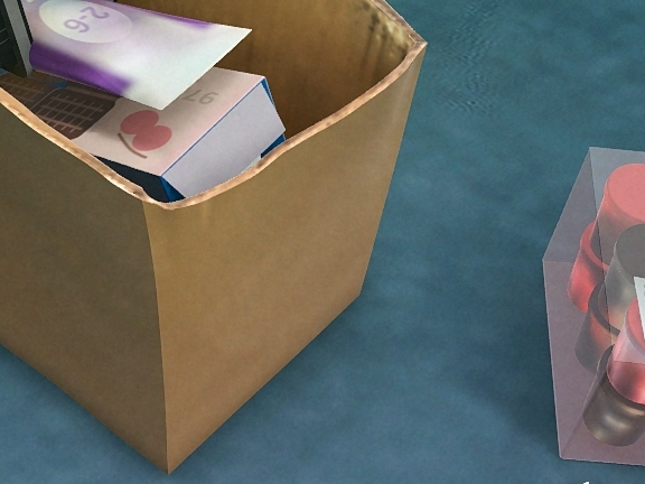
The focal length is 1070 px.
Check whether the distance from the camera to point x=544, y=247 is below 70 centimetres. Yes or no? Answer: yes
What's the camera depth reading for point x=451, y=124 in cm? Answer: 56.6 centimetres
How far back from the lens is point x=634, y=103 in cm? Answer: 59.1 centimetres
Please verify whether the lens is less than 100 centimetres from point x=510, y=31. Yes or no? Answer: yes
